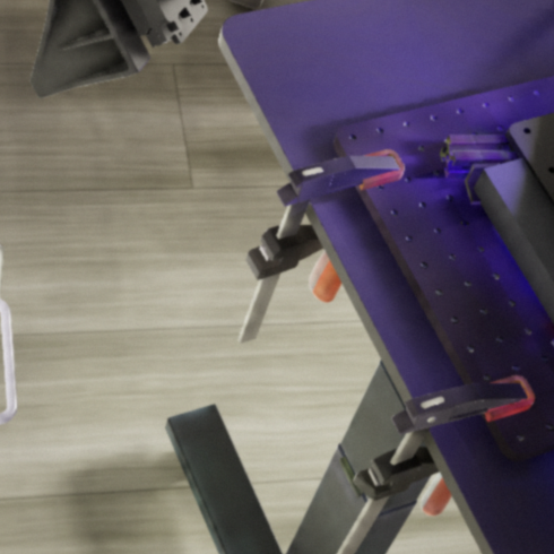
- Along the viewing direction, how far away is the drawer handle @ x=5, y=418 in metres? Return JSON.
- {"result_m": 1.13}
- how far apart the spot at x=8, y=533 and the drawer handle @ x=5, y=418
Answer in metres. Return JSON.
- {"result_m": 0.77}
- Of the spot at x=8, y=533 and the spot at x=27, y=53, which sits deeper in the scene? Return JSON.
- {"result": "spot at x=27, y=53"}
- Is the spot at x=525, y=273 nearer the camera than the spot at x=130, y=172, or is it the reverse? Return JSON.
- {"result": "spot at x=525, y=273"}
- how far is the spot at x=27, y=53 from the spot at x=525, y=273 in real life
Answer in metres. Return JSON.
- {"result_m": 1.26}
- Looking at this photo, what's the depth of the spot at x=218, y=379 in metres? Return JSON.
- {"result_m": 2.03}
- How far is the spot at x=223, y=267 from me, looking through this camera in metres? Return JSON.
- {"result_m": 2.13}
